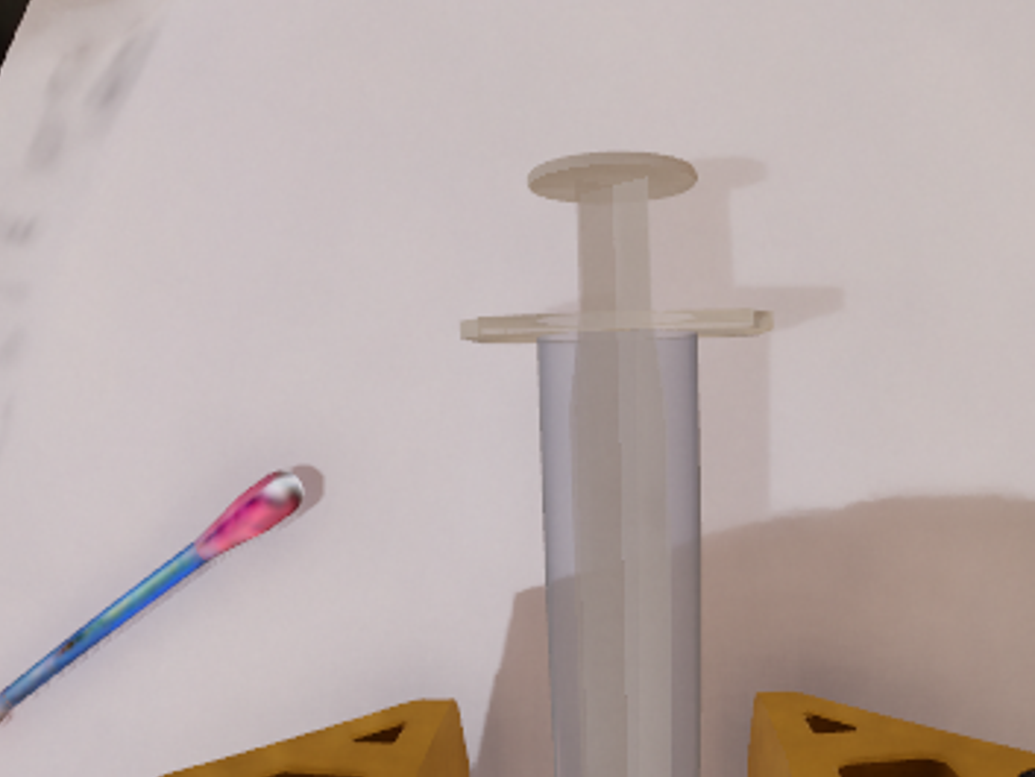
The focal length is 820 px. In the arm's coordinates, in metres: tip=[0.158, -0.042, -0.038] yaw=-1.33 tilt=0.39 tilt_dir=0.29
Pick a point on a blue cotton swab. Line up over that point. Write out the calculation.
Blue cotton swab: pixel (277, 494)
Going straight down, the gripper lands at: (608, 711)
Offset right in the picture ≈ -0.041 m
Offset up in the picture ≈ 0.027 m
Picture right, in the arm's axes = (cos(yaw), sin(yaw)) = (cos(-1.33), sin(-1.33)) = (0.238, -0.971)
Picture up, in the arm's axes = (-sin(yaw), cos(yaw)) = (0.971, 0.238)
Move = offset right × picture right + offset up × picture up = -0.041 × (0.238, -0.971) + 0.027 × (0.971, 0.238) = (0.016, 0.046) m
Target = tip + move = (0.158, -0.042) + (0.016, 0.046) = (0.174, 0.004) m
Distance to move = √(0.016² + 0.046²) = 0.049 m
Lined up before the move (within 0.02 m)? 0.049 ≥ 0.02, so no
